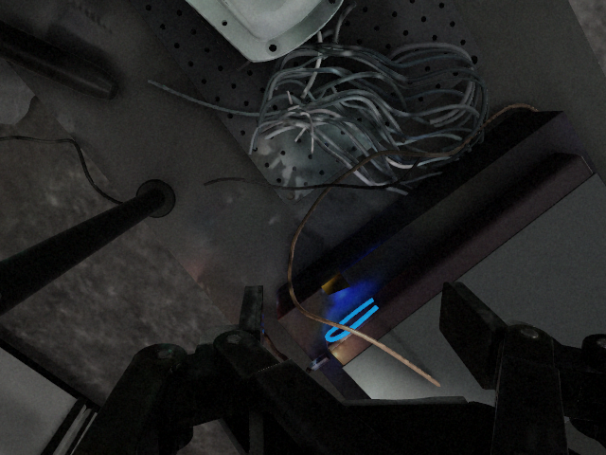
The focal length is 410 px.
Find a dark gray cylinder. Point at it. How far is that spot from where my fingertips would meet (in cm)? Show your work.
Where the fingertips would meet: pixel (347, 299), depth ≈ 17.2 cm
Dark gray cylinder: pixel (96, 79), depth ≈ 48.0 cm
Forward = object depth - fingertip depth = 48.0 - 17.2 = 30.8 cm
Right of the fingertips ≈ -24.4 cm
Down from the fingertips ≈ -20.2 cm
Distance = √(forward² + right² + down²) = √(30.8² + (-24.4)² + (-20.2)²) = 44.2 cm
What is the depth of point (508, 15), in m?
0.511
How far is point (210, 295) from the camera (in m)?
0.591
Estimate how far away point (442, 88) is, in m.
0.507
